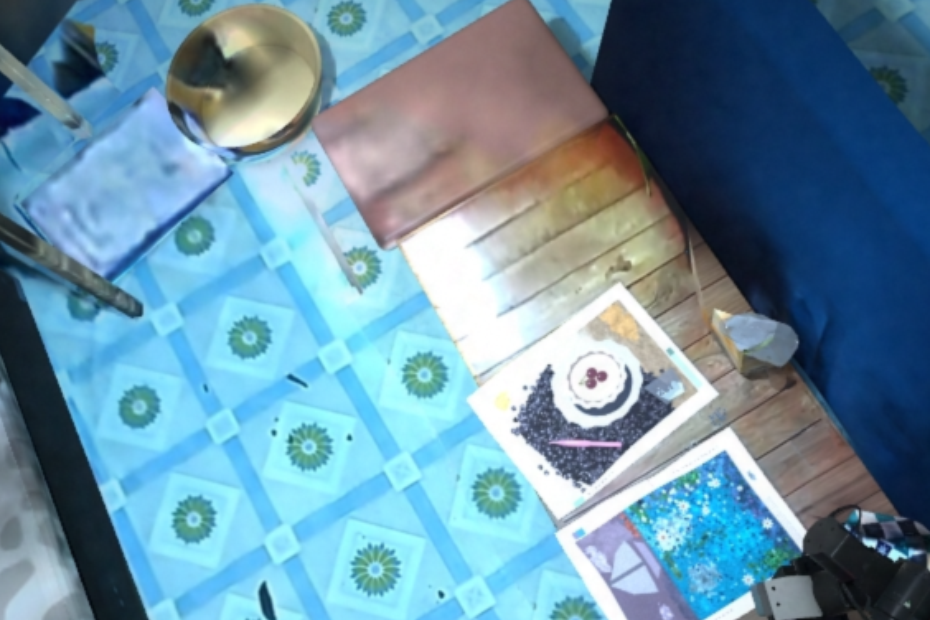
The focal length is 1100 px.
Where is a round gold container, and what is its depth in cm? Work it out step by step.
Location: (220, 88)
Edge pixels: (243, 5), (243, 163)
Span in pixels = 163 - 5 = 158 px
Real span ~ 36.4 cm
Depth = focal length * real span / span in pixels = 1100 * 36.4 / 158 = 253.4 cm
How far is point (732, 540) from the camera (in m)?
1.734
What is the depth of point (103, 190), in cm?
251.9
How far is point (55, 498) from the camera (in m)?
2.069
